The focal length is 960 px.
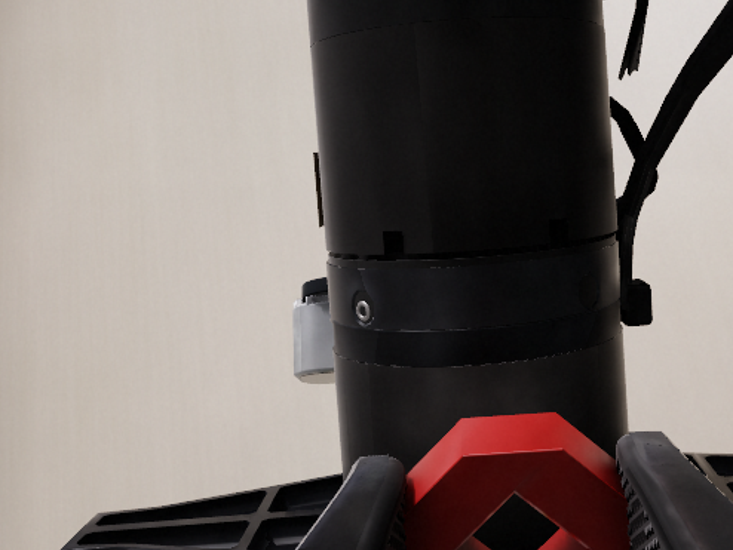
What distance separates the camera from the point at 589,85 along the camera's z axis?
0.166 metres

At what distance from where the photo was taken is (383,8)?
15.9 cm

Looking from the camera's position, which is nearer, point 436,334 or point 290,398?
point 436,334

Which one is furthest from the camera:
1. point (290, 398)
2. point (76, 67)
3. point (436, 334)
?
point (76, 67)

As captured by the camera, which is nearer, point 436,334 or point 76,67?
point 436,334

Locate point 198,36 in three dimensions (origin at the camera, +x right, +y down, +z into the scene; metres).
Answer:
(-0.119, -0.171, 0.693)

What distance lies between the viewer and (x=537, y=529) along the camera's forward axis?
0.166m

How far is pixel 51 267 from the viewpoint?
718 millimetres

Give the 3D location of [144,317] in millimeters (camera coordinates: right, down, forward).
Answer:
(-142, 27, 649)

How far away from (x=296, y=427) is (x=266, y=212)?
139 mm

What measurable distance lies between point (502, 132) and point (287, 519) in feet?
0.296

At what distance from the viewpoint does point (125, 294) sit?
666mm

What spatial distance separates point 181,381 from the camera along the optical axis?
61.5 centimetres

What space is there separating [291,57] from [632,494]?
557 millimetres

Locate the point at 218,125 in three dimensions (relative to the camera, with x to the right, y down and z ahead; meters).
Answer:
(-0.098, -0.101, 0.656)

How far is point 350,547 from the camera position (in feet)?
0.323

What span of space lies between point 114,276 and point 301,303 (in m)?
0.437

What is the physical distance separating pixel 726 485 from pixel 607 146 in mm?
72

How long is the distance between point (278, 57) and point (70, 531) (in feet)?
1.077

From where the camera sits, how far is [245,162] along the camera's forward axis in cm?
63.2

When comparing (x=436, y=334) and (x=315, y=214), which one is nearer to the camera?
(x=436, y=334)

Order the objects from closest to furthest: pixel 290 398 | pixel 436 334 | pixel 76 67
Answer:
pixel 436 334
pixel 290 398
pixel 76 67

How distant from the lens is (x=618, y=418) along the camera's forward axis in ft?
0.577
